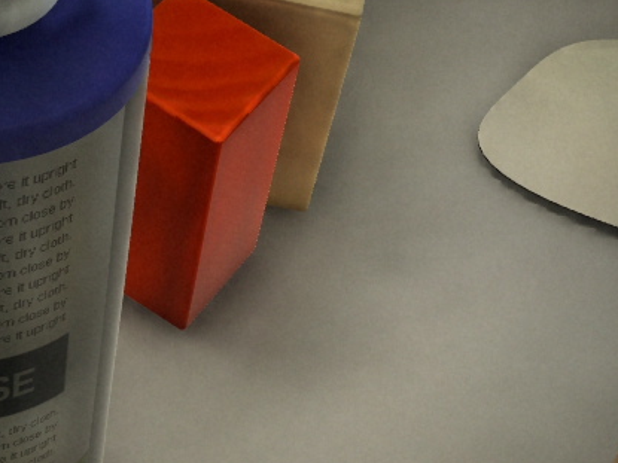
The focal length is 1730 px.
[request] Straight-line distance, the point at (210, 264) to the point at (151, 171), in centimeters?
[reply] 2.8 cm
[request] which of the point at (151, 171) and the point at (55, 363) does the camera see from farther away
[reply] the point at (151, 171)
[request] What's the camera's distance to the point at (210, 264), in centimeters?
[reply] 35.0 cm
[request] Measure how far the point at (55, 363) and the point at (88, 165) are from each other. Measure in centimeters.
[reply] 4.0 cm
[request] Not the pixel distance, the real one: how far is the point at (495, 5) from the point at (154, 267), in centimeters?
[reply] 13.6 cm
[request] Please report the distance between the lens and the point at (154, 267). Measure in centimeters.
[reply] 35.0 cm
